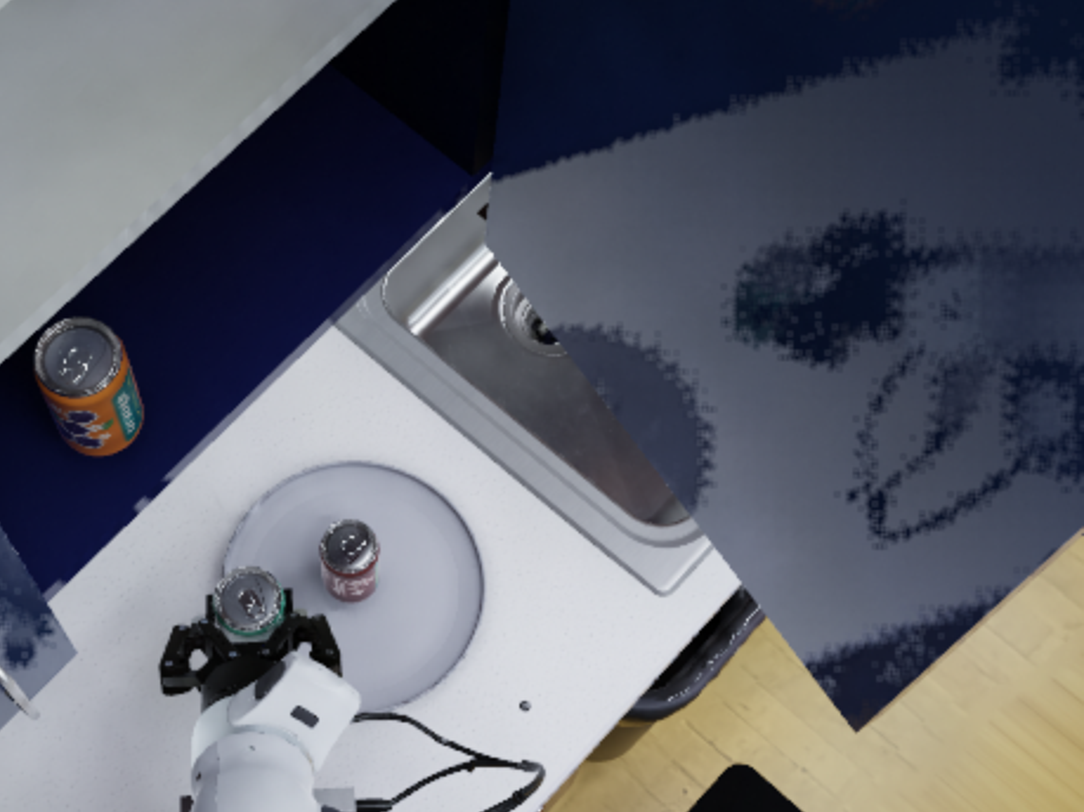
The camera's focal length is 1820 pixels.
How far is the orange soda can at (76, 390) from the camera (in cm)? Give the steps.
Real span ≈ 5.6 cm
Edge pixels: (45, 401), (132, 372)
Span in pixels = √((132 − 45)² + (401 − 372)²) = 92 px
Depth = focal length × real span ÷ span in pixels = 1820 × 5.6 ÷ 92 = 110.8 cm
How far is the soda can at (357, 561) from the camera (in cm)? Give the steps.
Real span ≈ 5.5 cm
Edge pixels: (321, 561), (379, 561)
Span in pixels = 379 − 321 = 58 px
Depth = focal length × real span ÷ span in pixels = 1820 × 5.5 ÷ 58 = 172.6 cm
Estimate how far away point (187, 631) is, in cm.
143.5
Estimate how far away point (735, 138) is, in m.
0.896
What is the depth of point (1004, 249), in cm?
74.1
